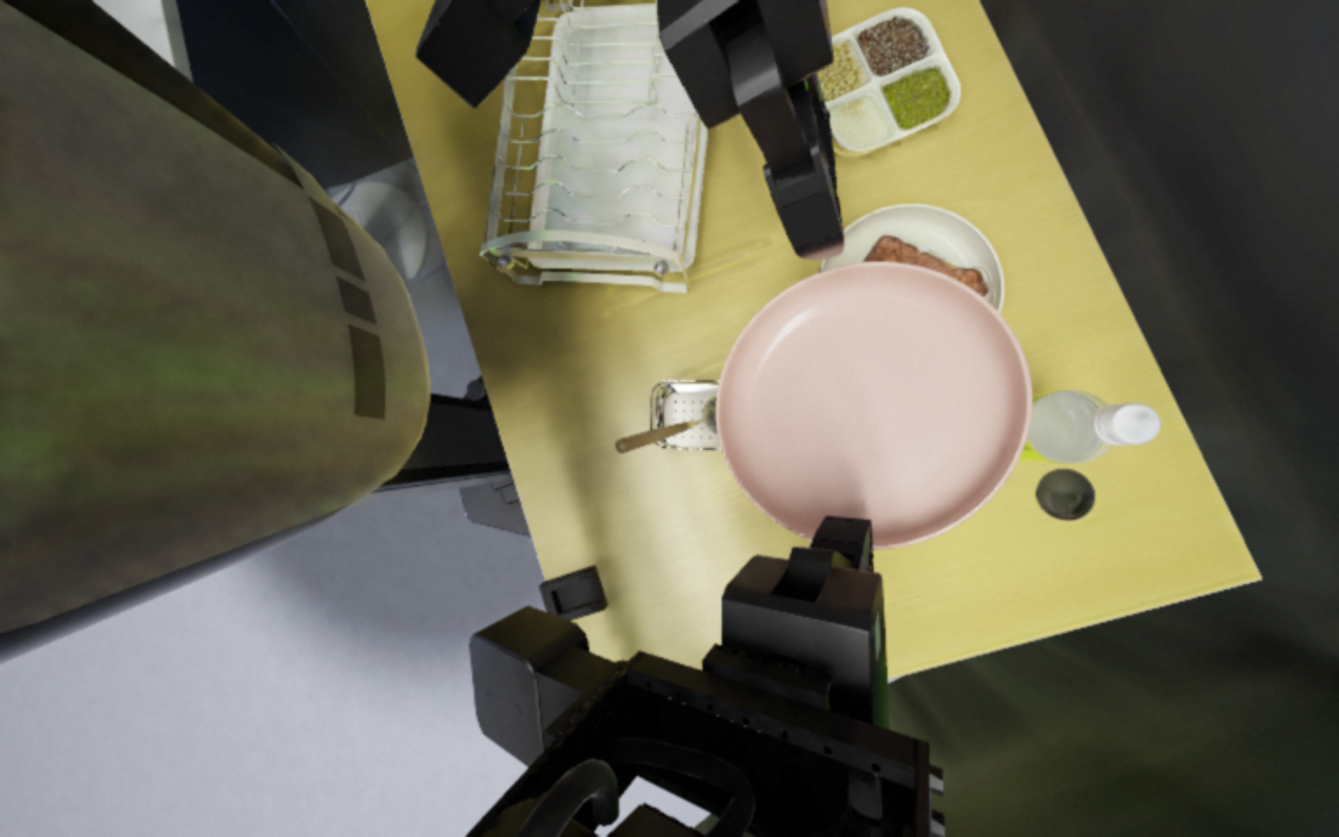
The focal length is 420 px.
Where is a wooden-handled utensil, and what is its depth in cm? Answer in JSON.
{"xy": [706, 414], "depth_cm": 53.0}
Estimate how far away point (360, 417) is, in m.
0.234
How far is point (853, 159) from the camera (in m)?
0.554
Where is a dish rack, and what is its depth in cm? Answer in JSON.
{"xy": [527, 238], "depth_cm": 46.8}
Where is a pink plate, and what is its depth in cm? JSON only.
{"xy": [916, 349], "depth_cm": 31.4}
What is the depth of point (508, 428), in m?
0.599
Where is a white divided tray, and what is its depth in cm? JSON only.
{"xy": [947, 77], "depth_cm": 52.9}
